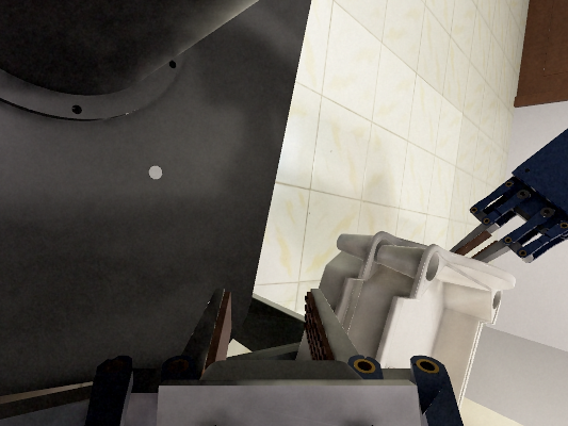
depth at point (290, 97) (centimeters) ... 38.0
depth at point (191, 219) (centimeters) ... 30.3
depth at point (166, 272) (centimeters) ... 29.0
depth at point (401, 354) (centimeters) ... 42.3
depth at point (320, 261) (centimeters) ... 106.6
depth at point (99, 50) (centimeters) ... 14.0
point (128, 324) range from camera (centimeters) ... 26.9
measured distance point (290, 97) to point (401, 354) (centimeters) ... 36.3
